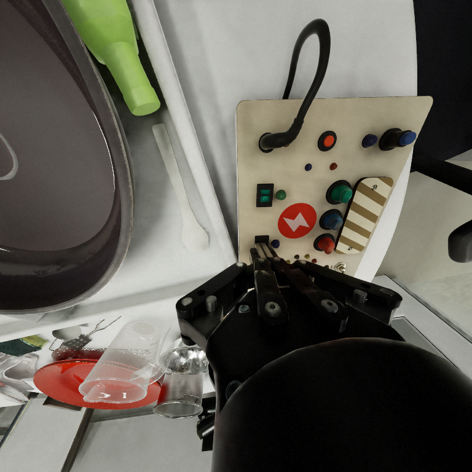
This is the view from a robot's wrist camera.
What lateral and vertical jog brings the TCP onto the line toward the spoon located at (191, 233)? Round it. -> 8 centimeters left, 1 centimeter up
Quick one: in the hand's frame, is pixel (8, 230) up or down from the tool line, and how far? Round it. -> 2 centimeters up
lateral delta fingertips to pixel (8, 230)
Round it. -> 28 centimeters left
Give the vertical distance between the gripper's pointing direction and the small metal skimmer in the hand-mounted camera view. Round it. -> 23 centimeters down
